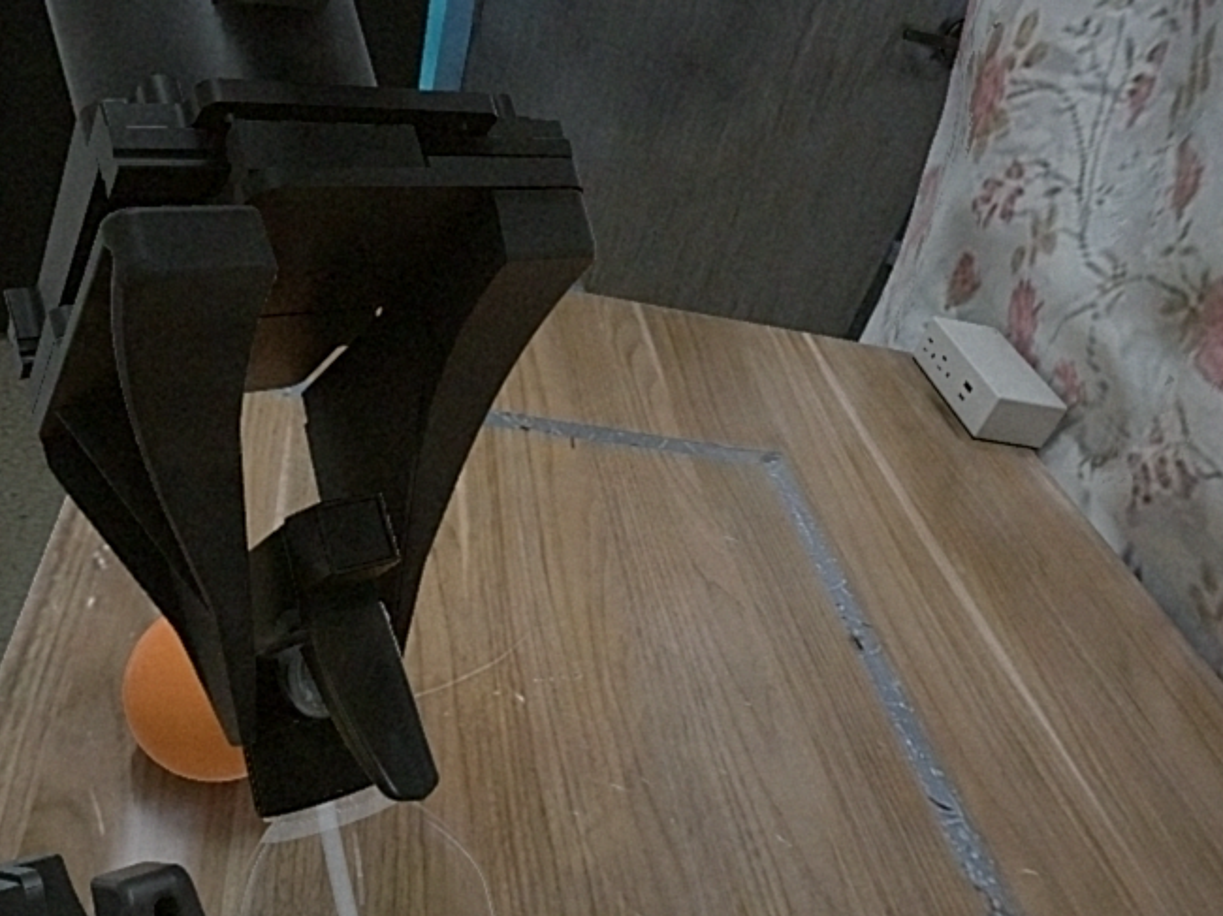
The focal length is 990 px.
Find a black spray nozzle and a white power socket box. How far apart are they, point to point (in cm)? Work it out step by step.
Black spray nozzle: at (328, 732), depth ≈ 21.5 cm
White power socket box: at (984, 410), depth ≈ 82.0 cm
Difference in the image plane ≈ 44.0 cm
Depth difference = 82.0 − 21.5 = 60.5 cm
Distance = √(difference in the image plane² + depth difference²) = √(44.0² + 60.5²) = 74.8 cm
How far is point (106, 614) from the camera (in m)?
0.472
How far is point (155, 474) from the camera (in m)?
0.166
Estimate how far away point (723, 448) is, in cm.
72.5
